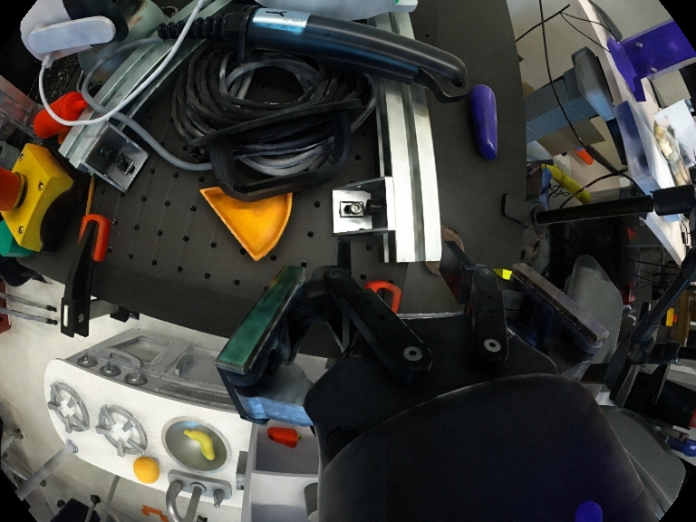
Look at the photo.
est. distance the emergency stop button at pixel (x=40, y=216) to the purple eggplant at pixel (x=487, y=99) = 471 mm
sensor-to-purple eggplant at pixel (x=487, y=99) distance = 256 mm
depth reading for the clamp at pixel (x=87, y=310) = 168 mm
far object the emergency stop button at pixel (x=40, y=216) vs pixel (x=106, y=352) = pixel (x=106, y=352)
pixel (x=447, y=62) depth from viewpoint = 169 mm
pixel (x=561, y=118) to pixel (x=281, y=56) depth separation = 212 mm
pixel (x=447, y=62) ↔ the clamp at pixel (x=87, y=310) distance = 364 mm
